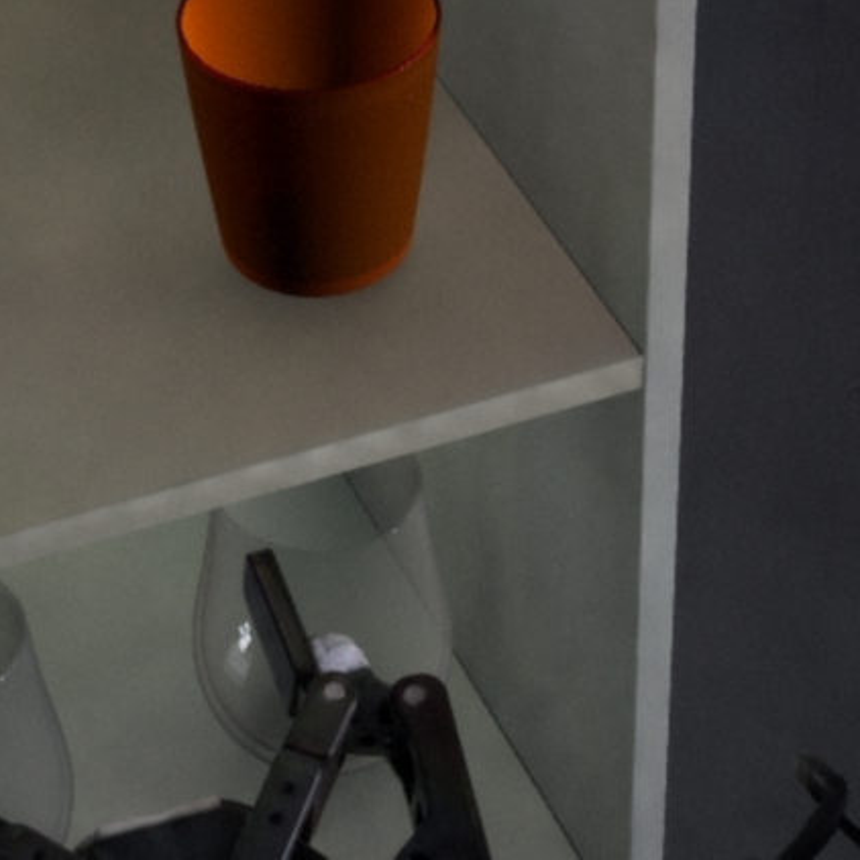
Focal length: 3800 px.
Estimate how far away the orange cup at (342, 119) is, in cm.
109.5
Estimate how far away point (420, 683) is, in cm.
90.5
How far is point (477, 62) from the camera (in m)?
1.169
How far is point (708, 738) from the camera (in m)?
2.837
